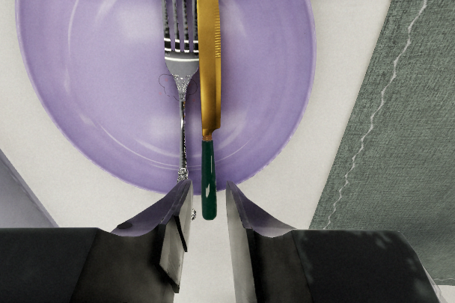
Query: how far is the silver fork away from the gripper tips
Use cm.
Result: 9.0 cm, roughly.
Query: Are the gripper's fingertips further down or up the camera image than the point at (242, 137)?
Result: In the camera image, the gripper's fingertips appear further down.
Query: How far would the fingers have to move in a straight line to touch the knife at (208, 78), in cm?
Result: The fingertips are 7.6 cm from the knife.
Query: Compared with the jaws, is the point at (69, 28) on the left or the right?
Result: I'm going with left.
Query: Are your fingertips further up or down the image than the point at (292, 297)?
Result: In the image, the fingertips appear further up.
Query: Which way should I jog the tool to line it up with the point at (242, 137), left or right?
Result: Right.
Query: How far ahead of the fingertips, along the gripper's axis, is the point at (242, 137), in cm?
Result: 6.5 cm ahead.
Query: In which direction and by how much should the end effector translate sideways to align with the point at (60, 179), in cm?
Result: Roughly 16.7 cm to the left for the point at (60, 179).
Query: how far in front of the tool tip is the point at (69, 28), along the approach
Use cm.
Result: 9.1 cm from the fingertips.
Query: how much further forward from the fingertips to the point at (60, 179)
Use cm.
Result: About 5.4 cm, forward only.
